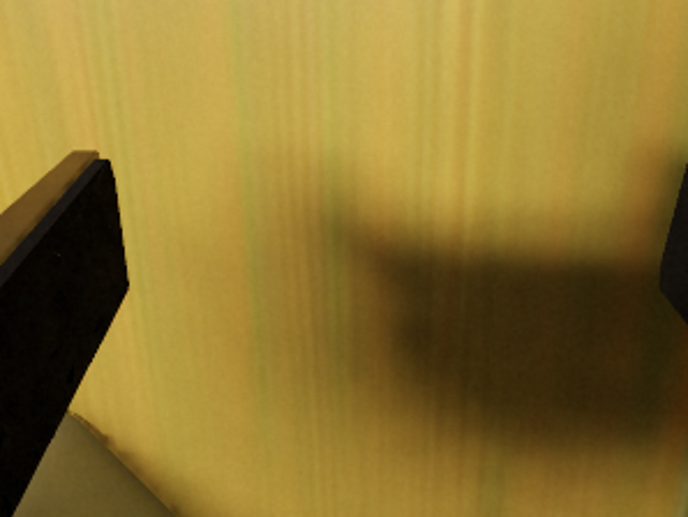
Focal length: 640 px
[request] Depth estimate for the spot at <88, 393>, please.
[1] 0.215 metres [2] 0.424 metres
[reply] 1
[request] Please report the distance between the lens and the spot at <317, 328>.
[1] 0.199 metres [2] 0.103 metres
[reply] 1
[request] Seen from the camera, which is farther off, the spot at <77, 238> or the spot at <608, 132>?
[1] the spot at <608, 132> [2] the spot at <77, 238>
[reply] 1
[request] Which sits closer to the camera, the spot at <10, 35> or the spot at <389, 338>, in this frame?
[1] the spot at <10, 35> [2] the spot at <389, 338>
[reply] 1
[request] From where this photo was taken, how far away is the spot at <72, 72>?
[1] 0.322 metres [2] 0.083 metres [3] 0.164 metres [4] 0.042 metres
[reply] 3
